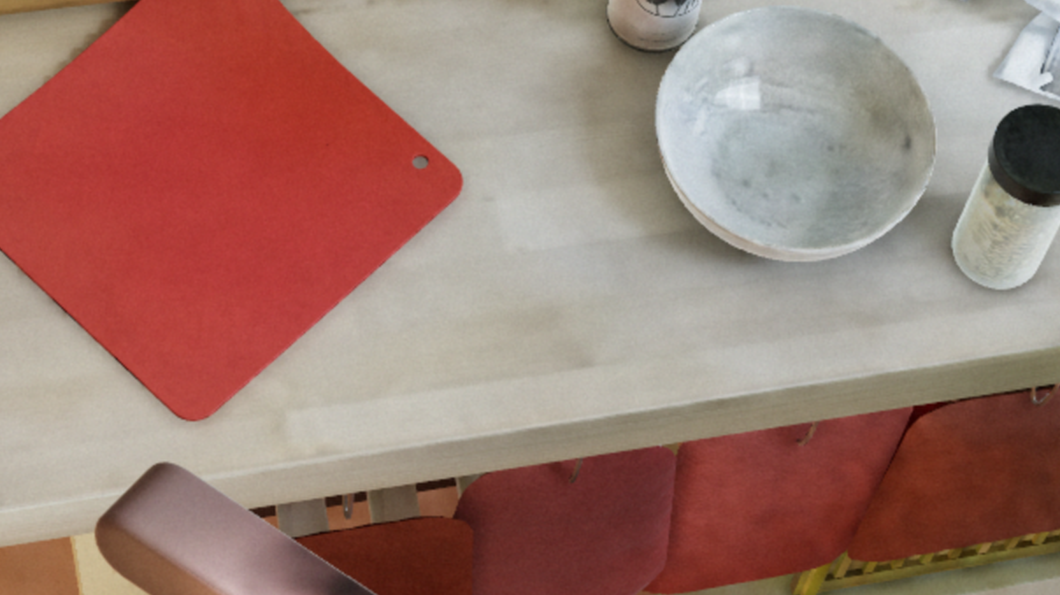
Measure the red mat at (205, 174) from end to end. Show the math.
Real span ~ 18.8 cm
Endpoints: (59, 305), (335, 59)
Apparent span = sqrt((335 - 59)**2 + (305 - 59)**2) = 370 px
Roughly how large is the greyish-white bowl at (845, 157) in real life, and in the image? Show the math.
Real span ~ 14.0 cm
Endpoints: (695, 33), (889, 228)
Apparent span = sqrt((889 - 695)**2 + (228 - 33)**2) = 275 px
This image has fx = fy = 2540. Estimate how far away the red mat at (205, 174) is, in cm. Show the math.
Depth = focal length * real span / apparent span = 2540 * 18.8 / 370 = 129.1 cm
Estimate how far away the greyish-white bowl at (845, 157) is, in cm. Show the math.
Depth = focal length * real span / apparent span = 2540 * 14.0 / 275 = 129.3 cm
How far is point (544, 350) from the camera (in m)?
1.238
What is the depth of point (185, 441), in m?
1.186
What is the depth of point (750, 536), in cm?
151.4
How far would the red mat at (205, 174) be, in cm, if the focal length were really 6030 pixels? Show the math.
Depth = focal length * real span / apparent span = 6030 * 18.8 / 370 = 306.4 cm
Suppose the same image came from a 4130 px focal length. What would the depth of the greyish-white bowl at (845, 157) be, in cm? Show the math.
Depth = focal length * real span / apparent span = 4130 * 14.0 / 275 = 210.3 cm
